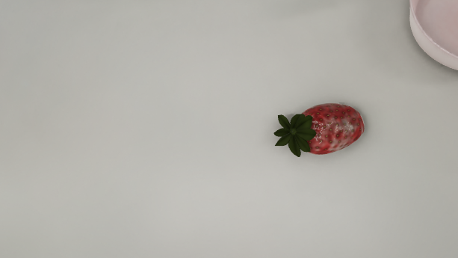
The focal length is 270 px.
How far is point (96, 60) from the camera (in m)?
0.37
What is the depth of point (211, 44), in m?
0.31
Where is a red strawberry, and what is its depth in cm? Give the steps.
Location: (320, 119)
Opposite edges: (280, 137), (363, 121)
Apparent size = sqrt((363 - 280)**2 + (137 - 121)**2) = 85 px
Physical size ~ 7.3 cm
Distance from the camera = focal length * physical size / apparent size = 270 * 7.3 / 85 = 23.2 cm
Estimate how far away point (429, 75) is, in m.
0.23
